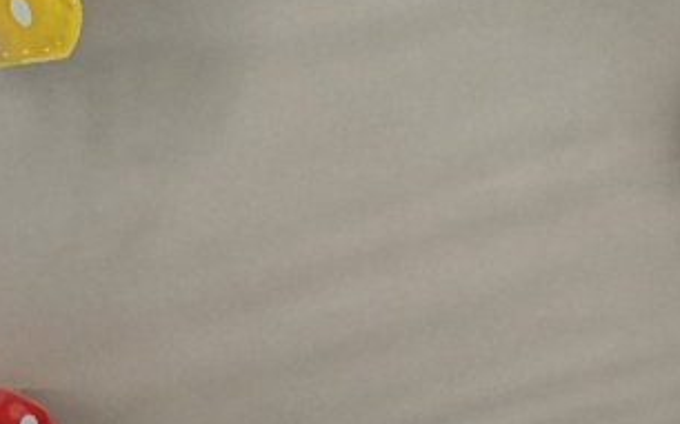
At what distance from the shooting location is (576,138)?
66mm

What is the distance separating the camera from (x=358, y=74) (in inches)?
2.72

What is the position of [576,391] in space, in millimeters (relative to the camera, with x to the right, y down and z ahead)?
(27, 21, 74)

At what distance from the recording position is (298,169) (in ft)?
0.24

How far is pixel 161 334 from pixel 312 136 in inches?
1.17

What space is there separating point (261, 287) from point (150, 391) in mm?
20

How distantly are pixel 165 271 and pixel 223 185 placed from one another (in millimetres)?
12

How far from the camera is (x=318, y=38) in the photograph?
0.07m

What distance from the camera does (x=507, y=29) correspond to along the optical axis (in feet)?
0.21

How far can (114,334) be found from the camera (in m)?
0.08

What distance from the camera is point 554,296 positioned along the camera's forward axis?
0.07 m

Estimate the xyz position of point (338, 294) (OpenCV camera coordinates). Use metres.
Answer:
(0.000, 0.009, 0.076)

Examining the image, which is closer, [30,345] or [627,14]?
[627,14]

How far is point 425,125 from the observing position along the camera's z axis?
6.9cm

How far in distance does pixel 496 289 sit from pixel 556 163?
0.050ft

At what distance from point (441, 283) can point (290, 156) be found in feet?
0.07

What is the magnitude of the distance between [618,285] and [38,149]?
0.204 ft

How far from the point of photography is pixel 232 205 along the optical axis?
7.6 cm

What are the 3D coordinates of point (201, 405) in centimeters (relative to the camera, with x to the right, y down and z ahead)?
(-1.6, 2.3, 8.4)
